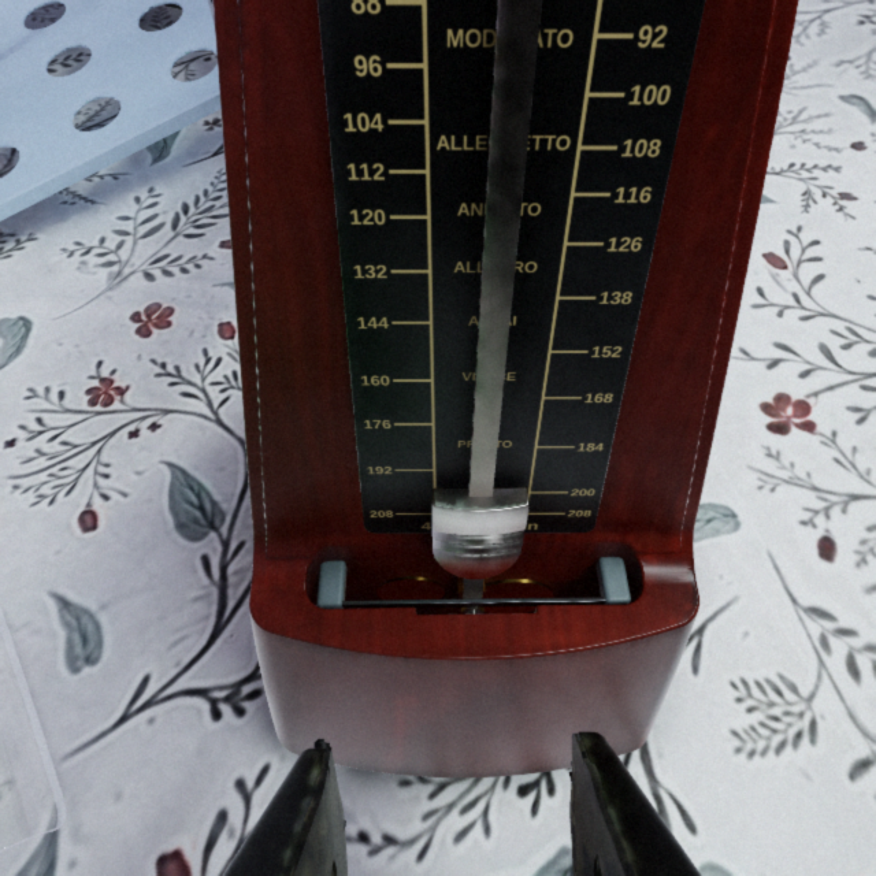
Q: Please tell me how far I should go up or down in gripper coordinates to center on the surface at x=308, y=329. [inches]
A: Up by 2.3 in.
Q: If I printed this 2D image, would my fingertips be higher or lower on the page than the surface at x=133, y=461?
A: Lower.
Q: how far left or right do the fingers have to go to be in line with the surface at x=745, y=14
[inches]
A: Right by 1.0 in.
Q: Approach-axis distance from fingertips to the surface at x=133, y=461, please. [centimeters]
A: 12.2 cm.
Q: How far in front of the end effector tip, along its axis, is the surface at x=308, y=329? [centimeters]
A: 2.1 cm.
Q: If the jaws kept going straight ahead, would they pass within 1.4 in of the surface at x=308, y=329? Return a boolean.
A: False
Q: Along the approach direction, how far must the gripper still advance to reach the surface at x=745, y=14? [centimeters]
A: 1.0 cm.
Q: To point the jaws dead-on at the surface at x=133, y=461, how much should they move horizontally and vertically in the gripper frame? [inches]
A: Left by 4.0 in, down by 0.7 in.
